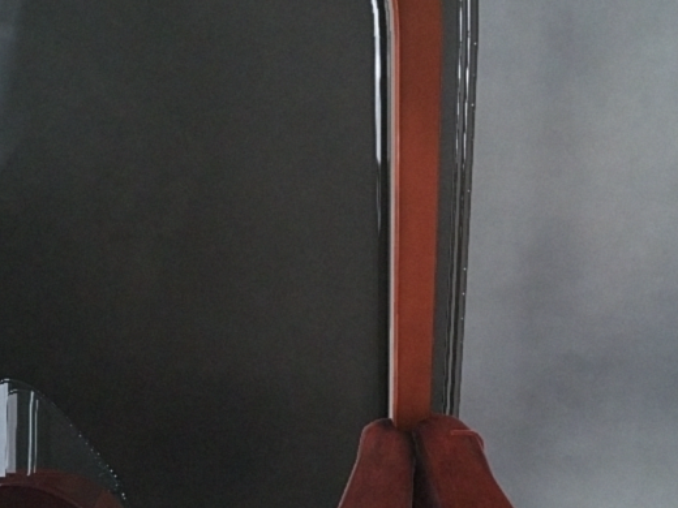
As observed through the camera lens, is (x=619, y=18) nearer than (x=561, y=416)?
Yes

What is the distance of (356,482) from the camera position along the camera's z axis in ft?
0.254

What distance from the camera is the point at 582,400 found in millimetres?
132

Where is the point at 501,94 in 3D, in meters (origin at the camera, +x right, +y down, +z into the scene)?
(0.031, -0.031, 0.108)

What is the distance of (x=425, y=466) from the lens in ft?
0.264

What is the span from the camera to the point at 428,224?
0.078 m

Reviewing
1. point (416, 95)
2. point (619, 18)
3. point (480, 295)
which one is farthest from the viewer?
point (480, 295)

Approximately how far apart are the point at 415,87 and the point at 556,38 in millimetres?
49

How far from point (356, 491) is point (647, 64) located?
0.092 m

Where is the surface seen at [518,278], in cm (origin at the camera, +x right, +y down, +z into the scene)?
(3.9, 0.5, 12.2)

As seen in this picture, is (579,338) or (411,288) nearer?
(411,288)

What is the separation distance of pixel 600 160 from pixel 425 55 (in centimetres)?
5.9

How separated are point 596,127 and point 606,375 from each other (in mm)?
58

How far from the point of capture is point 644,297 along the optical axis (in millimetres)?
122

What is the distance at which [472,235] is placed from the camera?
0.119 metres

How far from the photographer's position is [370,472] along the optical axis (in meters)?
0.079

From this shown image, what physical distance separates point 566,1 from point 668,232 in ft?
0.169

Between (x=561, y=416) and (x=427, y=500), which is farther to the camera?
(x=561, y=416)

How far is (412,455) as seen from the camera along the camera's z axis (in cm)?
8.4

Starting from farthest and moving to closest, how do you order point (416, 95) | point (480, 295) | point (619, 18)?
point (480, 295), point (619, 18), point (416, 95)

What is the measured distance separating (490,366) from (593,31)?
0.073 meters

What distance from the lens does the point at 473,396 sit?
0.437 ft

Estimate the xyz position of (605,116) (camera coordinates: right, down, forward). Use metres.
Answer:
(0.052, -0.027, 0.109)
